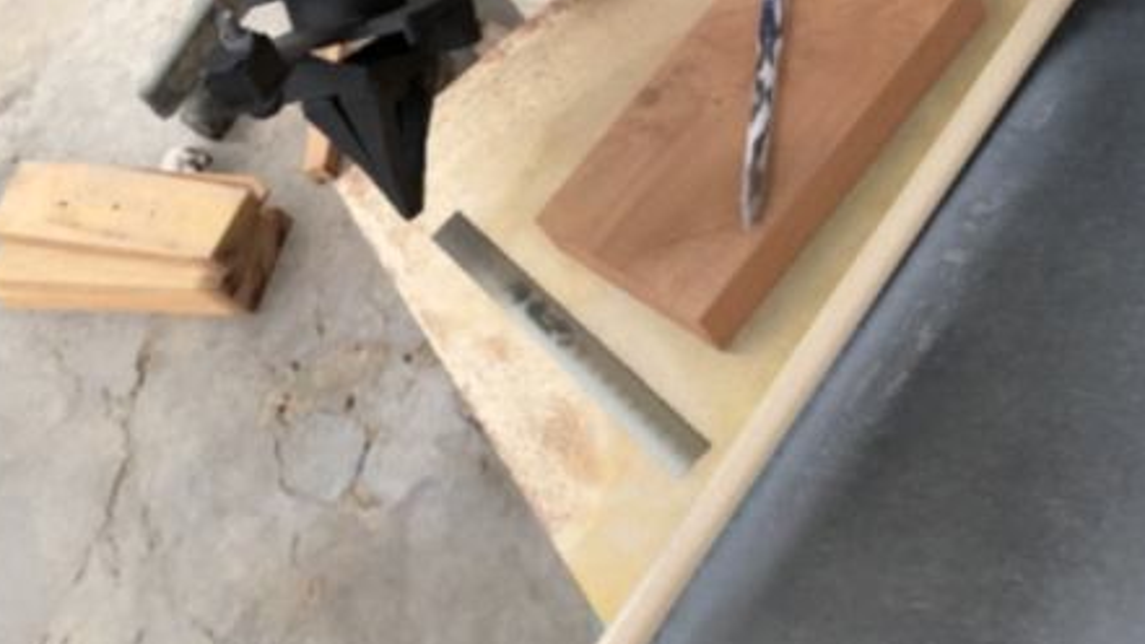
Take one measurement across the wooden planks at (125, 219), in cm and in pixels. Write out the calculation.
Physical span ~ 9.6 cm
Opposite edges: (120, 259), (132, 168)
Apparent span = sqrt((132 - 120)**2 + (259 - 168)**2) = 92 px
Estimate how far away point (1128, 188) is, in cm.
49.2
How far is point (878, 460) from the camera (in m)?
0.483
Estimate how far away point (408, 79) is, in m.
0.644
